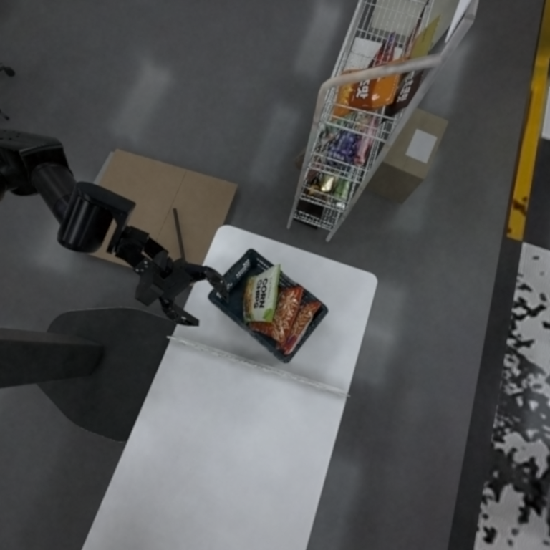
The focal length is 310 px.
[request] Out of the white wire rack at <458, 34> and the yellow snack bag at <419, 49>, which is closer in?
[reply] white wire rack
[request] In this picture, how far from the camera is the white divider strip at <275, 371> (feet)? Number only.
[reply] 3
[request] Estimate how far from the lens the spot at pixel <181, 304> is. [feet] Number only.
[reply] 6
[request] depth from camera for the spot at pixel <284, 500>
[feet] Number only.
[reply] 3
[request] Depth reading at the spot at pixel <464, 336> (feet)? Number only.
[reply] 6
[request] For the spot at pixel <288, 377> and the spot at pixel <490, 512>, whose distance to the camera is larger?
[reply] spot at pixel <490, 512>
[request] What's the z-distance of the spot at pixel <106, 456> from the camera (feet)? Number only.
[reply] 5
